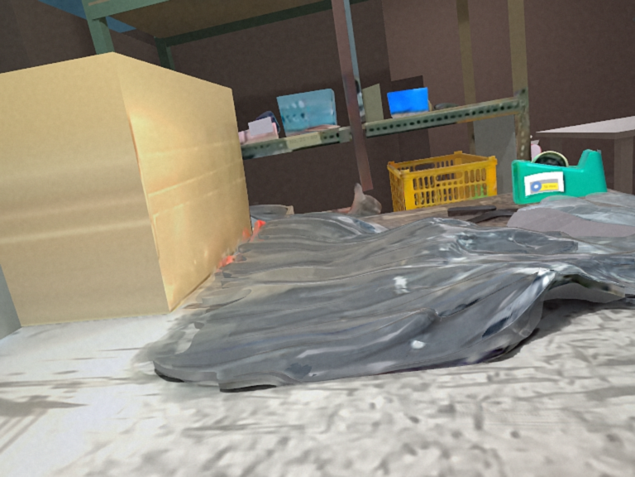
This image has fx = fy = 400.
Measured point to point, the green tape dispenser @ (580,180) and the yellow plastic crate @ (399,189) are 529 mm apart.
In this image, the depth of the blue bin @ (415,101) is roughly 1118 mm.
Of the green tape dispenser @ (580,180) and the yellow plastic crate @ (399,189), the more distant from the viewpoint is the yellow plastic crate.
